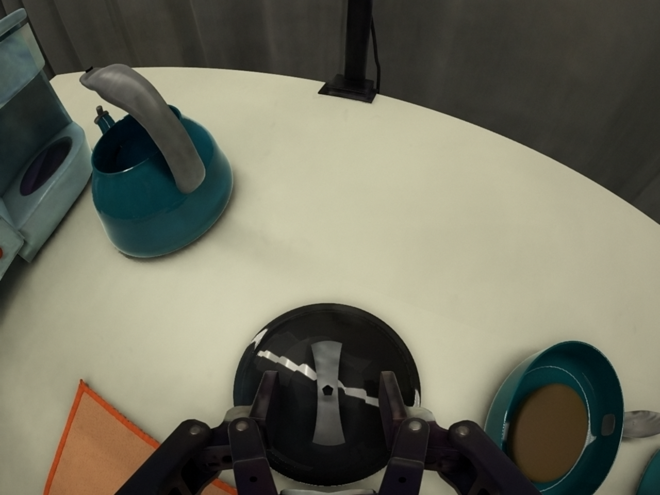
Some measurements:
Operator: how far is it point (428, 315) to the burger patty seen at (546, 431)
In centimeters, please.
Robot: 11.6 cm
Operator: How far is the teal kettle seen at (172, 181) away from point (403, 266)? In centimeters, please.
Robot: 16.7 cm
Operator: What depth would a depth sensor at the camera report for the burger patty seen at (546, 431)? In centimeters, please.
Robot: 12.7 cm
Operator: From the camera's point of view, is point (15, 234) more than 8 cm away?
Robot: yes
